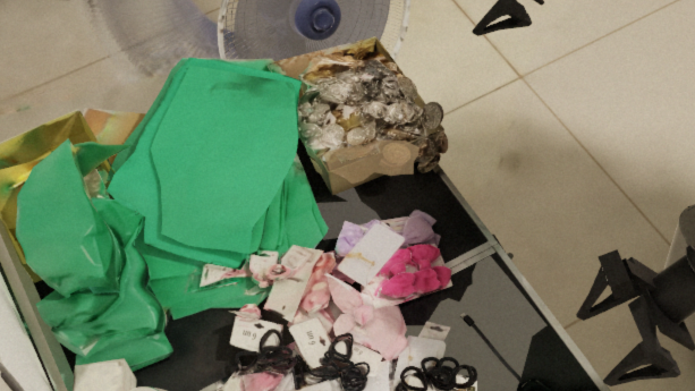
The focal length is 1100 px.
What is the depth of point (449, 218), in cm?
157.5
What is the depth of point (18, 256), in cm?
149.1
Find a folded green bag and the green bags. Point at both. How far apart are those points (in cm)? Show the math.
Folded green bag: at (73, 248), depth ≈ 142.3 cm
Green bags: at (228, 132), depth ≈ 157.5 cm
Difference across the image ≈ 23.4 cm
Depth difference = 157.5 − 142.3 = 15.2 cm
Total distance = √(difference across the image² + depth difference²) = √(23.4² + 15.2²) = 27.9 cm
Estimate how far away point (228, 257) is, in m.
1.514
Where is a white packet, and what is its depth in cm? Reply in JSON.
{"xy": [376, 389], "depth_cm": 139.3}
